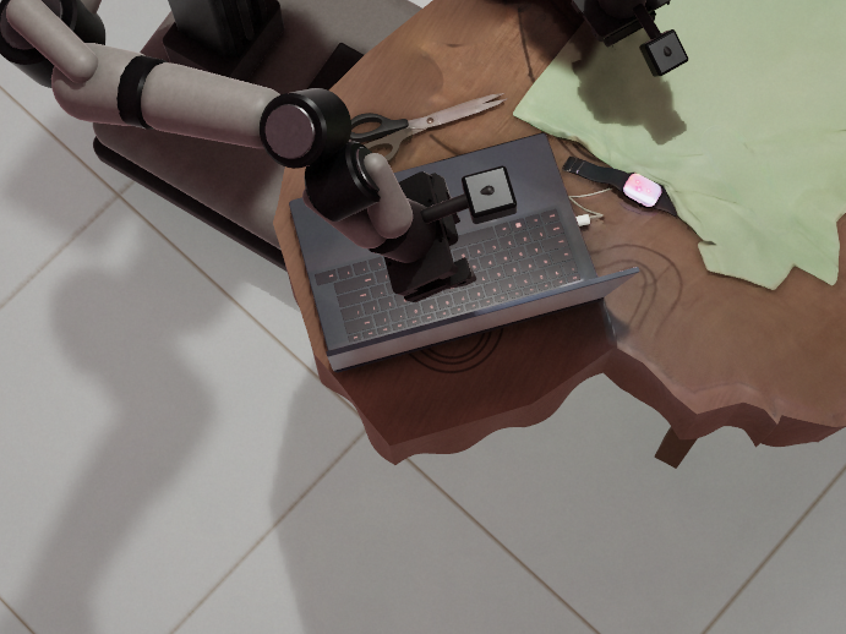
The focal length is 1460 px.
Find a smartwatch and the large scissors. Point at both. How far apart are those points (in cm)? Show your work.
Smartwatch: at (659, 200), depth: about 175.1 cm
Large scissors: at (402, 126), depth: about 180.1 cm
Difference across the image: about 32.1 cm
Depth difference = 180.1 - 175.1 = 5.0 cm
Straight-line distance = sqrt(difference across the image^2 + depth difference^2) = sqrt(32.1^2 + 5.0^2) = 32.5 cm
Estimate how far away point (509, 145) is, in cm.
177.6
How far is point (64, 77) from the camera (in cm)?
130.7
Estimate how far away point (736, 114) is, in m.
1.802
